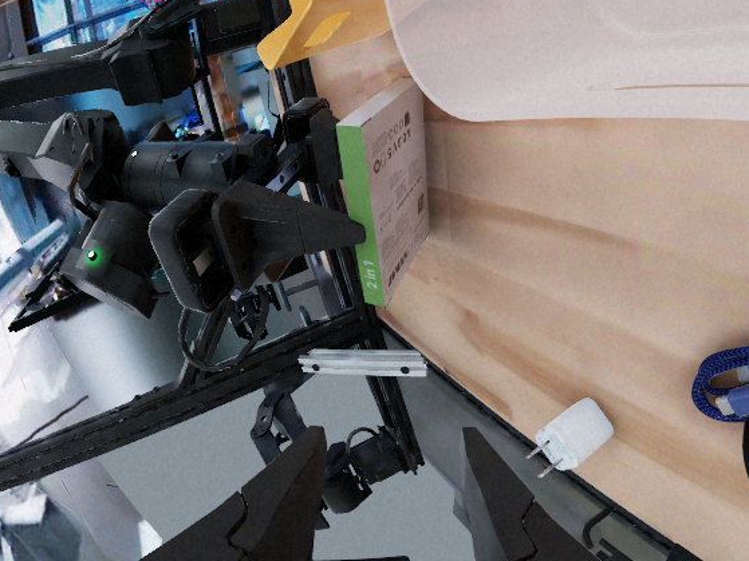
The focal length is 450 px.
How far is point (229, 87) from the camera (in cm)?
125.8
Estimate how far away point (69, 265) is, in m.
0.231
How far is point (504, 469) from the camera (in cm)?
9.1
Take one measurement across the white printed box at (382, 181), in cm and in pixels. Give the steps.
Real size: about 12.1 cm
Edges: (378, 93), (389, 302)
Size in the image = sqrt((389 - 378)^2 + (302 - 93)^2) = 209 px
